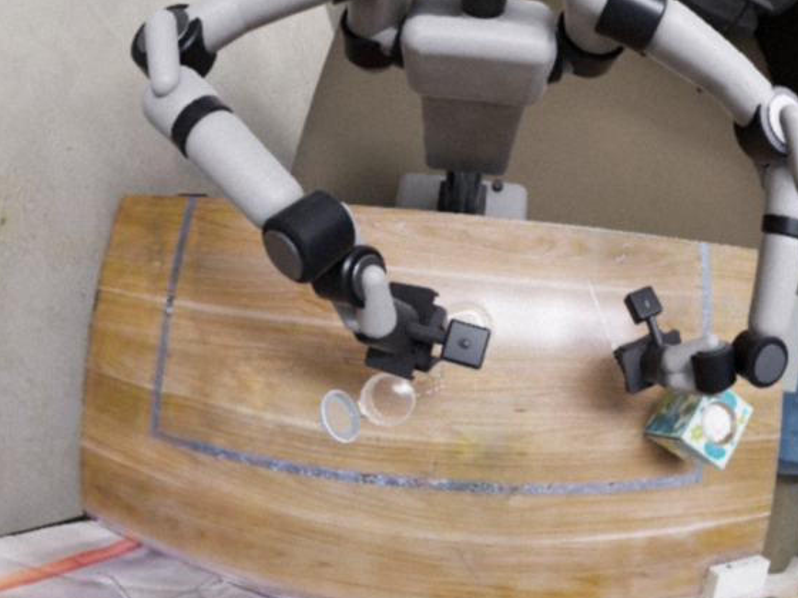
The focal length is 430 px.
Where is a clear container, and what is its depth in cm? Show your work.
Location: (384, 409)
Endpoints: (369, 378), (387, 427)
Apparent size = √((387 - 369)² + (427 - 378)²) = 52 px
Actual size ≈ 7.6 cm
Depth = focal length × actual size / apparent size = 430 × 7.6 / 52 = 62.8 cm
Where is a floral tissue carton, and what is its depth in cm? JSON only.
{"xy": [687, 409], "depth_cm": 57.1}
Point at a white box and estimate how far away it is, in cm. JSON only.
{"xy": [734, 583], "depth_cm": 53.5}
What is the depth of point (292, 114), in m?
1.650
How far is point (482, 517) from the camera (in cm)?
62.5
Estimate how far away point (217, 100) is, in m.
0.339
